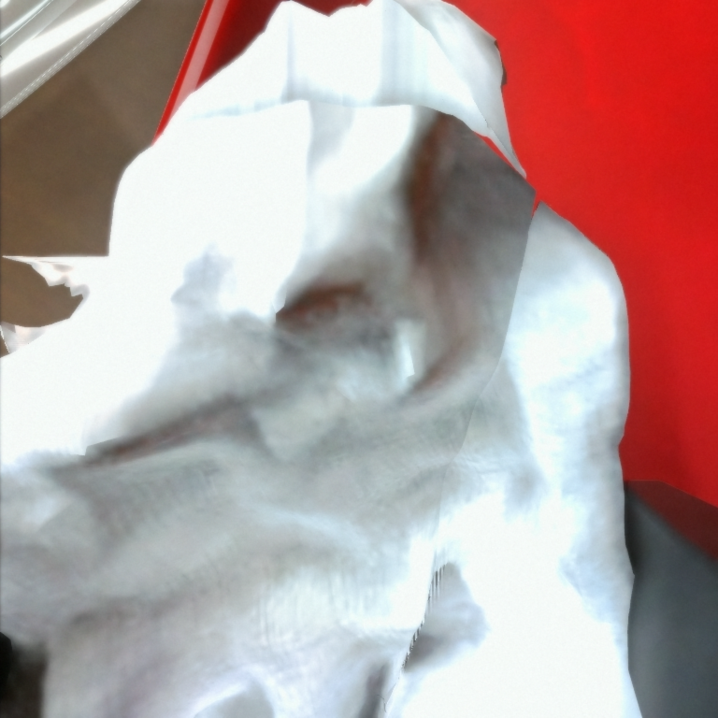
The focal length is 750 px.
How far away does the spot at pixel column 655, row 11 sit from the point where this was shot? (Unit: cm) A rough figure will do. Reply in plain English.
Along the camera's viewing axis, the spot at pixel column 655, row 11 is 12 cm out.
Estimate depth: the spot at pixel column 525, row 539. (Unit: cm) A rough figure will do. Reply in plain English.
As far as I can tell, the spot at pixel column 525, row 539 is 7 cm from the camera.
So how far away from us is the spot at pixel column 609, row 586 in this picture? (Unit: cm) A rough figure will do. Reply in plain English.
The spot at pixel column 609, row 586 has a depth from the camera of 6 cm.
